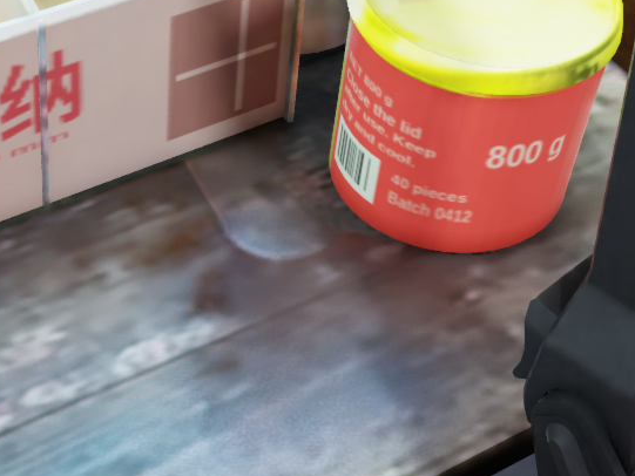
**Question:** The point at (313, 279) is how far from the point at (94, 278)?
A: 8 inches B: 16 inches C: 4 inches
**Answer:** C

**Question:** Depth check: is the point at (304, 47) in front of the point at (94, 278) from the camera's point of view?
A: No B: Yes
**Answer:** A

**Question:** What distance separates the point at (313, 279) from the camera?
A: 34 inches B: 19 inches
**Answer:** A

**Question:** Next, the distance between the point at (524, 171) and the point at (198, 245).
A: 21 inches B: 7 inches C: 12 inches
**Answer:** B

